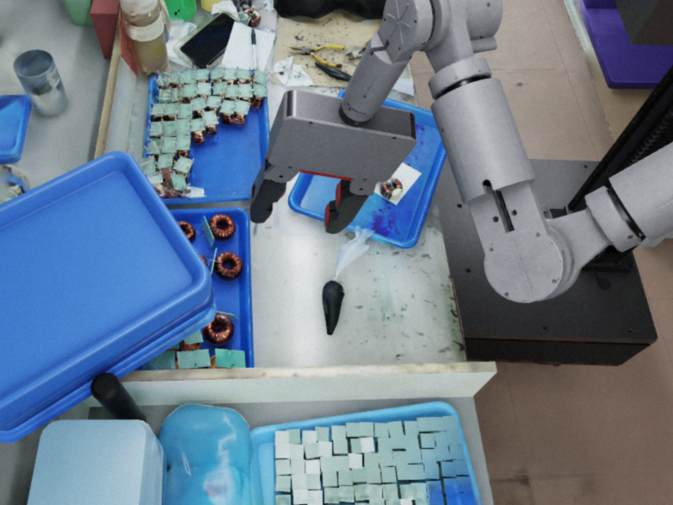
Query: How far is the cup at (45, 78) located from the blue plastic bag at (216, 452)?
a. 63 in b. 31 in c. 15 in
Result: b.
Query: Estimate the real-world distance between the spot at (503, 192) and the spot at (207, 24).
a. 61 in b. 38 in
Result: b.
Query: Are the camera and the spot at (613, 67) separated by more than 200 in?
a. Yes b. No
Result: b.
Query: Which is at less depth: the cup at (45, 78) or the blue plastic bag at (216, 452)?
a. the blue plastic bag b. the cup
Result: a.
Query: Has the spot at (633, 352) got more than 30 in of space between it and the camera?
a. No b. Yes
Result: b.
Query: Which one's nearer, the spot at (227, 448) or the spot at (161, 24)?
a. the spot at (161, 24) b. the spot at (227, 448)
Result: b.
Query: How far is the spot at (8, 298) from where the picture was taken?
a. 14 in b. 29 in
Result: b.
